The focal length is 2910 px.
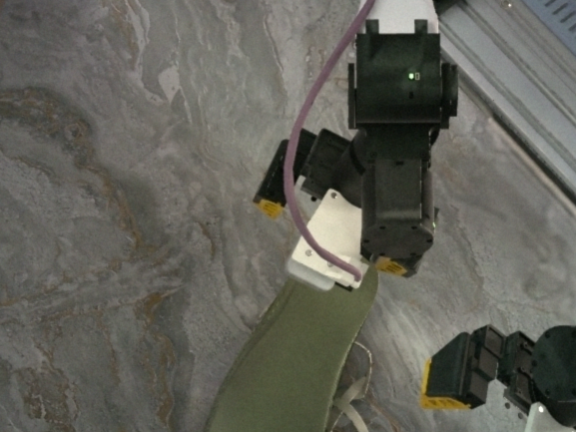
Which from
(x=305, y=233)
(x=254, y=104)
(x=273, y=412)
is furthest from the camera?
(x=254, y=104)

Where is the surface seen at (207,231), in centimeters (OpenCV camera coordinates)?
(-7.3, 1.4, 263.6)

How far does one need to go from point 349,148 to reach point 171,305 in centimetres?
32.2

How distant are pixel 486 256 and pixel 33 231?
1.346ft

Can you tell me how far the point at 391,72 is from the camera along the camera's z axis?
224.6cm

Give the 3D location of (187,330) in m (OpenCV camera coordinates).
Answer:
(-0.090, 0.102, 2.598)

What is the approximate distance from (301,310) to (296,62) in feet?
0.953

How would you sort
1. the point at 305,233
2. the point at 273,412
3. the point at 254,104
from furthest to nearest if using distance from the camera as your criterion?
the point at 254,104 → the point at 273,412 → the point at 305,233

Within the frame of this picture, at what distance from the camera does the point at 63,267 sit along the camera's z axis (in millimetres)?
2625

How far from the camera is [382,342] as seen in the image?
2589 mm

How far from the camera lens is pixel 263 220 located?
103.88 inches

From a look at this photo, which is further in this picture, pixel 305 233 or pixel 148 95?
pixel 148 95

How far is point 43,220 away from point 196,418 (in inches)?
9.33

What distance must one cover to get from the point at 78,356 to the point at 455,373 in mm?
447

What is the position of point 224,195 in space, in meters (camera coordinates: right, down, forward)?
(-0.058, -0.019, 2.650)

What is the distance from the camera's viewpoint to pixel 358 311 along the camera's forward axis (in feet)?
8.296

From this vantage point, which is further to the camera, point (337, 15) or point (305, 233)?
point (337, 15)

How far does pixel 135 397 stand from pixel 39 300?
0.128 metres

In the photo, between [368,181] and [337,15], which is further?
[337,15]

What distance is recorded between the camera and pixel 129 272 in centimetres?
262.2

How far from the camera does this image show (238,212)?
264.3cm

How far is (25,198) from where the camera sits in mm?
2653

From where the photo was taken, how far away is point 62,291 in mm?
2616
